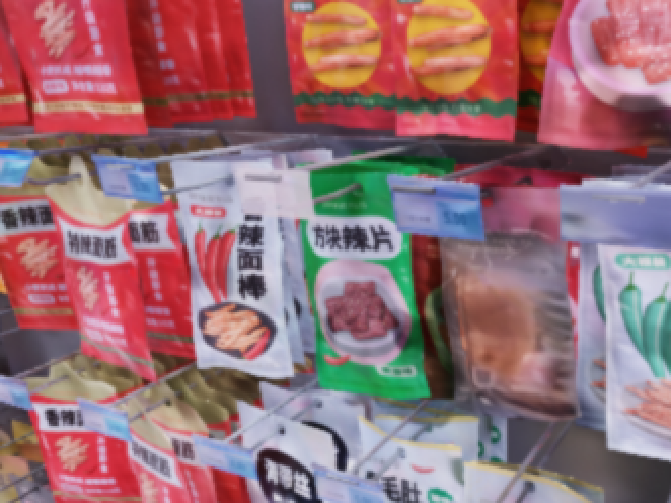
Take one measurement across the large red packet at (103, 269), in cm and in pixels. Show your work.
True size ~ 26.9 cm
Edge pixels: (79, 156), (125, 366)
Size in pixels = sqrt((125 - 79)**2 + (366 - 156)**2) = 215 px
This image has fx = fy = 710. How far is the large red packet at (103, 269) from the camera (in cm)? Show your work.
Depth = focal length * true size / size in pixels = 710 * 26.9 / 215 = 88.8 cm
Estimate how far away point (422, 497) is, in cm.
84.2
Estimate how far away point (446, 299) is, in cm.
74.4
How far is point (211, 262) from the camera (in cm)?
86.8
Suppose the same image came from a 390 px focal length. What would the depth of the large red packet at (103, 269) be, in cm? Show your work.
Depth = focal length * true size / size in pixels = 390 * 26.9 / 215 = 48.8 cm
